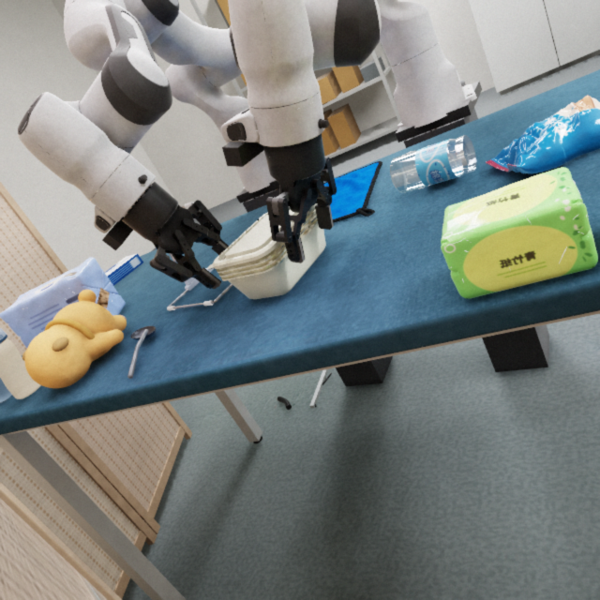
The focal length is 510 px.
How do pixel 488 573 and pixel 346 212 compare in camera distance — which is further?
pixel 488 573

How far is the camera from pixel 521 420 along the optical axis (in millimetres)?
1275

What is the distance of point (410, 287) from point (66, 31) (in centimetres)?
73.0

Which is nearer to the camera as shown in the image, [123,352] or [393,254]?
[393,254]

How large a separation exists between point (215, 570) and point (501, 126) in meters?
1.253

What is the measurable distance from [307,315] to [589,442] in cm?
85.7

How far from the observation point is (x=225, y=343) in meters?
0.695

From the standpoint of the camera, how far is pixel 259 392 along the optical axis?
6.479 ft

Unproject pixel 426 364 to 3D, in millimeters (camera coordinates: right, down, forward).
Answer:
(407, 207, 1639)

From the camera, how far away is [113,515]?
143.9cm

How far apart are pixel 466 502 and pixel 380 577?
254 millimetres

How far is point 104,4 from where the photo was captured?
0.845 m

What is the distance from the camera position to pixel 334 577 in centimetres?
115.5

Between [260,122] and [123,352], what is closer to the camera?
[260,122]

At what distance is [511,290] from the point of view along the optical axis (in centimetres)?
48.8

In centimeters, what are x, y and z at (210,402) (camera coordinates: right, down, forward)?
(-36.8, 42.2, 208.6)

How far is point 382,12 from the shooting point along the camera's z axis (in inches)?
41.50

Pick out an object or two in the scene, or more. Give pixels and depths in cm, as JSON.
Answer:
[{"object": "yellow plush toy", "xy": [67, 338], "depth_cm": 81.2}, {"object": "green tissue pack", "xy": [510, 222], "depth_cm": 45.2}, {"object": "blue snack bag", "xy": [567, 142], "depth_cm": 65.2}, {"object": "clear jar", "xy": [402, 173], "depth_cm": 82.2}, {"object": "blue towel", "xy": [351, 203], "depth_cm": 93.7}]
